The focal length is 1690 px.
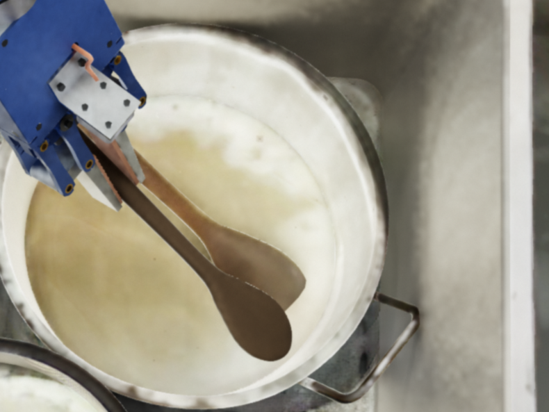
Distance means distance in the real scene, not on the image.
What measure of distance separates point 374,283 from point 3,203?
0.247 meters

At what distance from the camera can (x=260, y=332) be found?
3.519ft

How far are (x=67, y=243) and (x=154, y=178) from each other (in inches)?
3.57

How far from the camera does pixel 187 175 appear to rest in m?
1.205

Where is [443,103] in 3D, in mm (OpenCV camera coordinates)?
(104, -63, 1041)

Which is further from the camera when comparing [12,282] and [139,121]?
[139,121]

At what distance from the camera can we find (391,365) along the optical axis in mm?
1146

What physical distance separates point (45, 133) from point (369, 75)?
38.1 cm

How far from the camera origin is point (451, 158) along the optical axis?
1008mm

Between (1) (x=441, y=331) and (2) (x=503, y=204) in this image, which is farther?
(1) (x=441, y=331)

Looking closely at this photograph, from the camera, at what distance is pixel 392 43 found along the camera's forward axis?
3.823 feet

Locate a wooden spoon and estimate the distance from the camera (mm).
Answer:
(260,324), 1072 mm

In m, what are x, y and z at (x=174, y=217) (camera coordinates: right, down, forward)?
(-0.071, 0.008, 1.195)

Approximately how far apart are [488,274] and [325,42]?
32.2 centimetres

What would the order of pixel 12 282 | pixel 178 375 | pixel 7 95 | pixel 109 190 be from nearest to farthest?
pixel 7 95 < pixel 109 190 < pixel 12 282 < pixel 178 375

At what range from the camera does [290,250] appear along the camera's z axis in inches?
47.26

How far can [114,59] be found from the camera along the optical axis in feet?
3.072

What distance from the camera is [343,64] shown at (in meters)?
1.215
